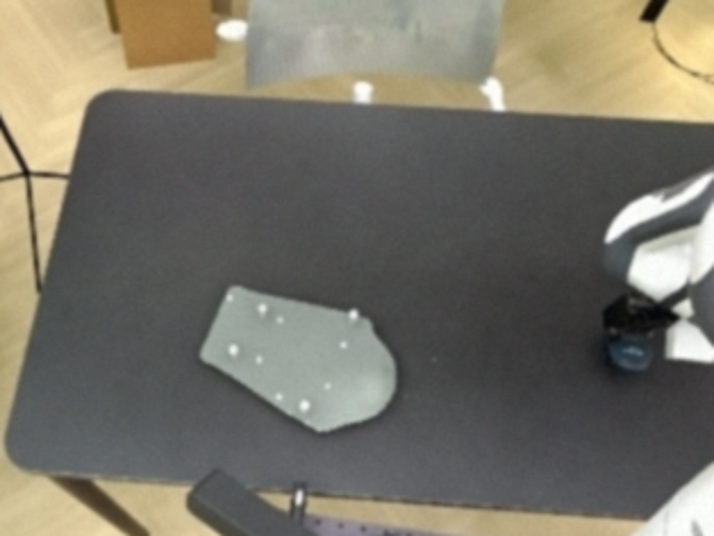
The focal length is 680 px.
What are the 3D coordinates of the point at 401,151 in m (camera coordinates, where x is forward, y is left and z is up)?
(1.206, -0.067, 0.189)

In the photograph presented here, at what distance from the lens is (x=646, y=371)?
1.038m

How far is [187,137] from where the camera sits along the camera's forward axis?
3.868 feet

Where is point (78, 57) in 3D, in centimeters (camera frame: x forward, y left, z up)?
(223.8, 92.3, 67.6)

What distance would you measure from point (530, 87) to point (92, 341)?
70.38 inches

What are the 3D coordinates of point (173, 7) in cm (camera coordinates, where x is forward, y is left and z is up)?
(208.6, 55.8, 76.1)

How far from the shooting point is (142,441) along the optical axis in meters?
0.901

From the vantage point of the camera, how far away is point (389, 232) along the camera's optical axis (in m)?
1.119

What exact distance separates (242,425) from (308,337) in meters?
0.161

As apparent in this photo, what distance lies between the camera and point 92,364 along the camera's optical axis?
951mm

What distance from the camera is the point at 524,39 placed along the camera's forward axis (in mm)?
2447

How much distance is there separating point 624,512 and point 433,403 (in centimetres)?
28.6

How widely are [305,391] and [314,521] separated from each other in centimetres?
17.9

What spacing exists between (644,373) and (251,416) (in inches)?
22.64

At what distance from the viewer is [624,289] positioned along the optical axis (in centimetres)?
110.7

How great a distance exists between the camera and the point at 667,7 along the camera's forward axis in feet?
8.468

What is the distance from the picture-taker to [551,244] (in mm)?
1137
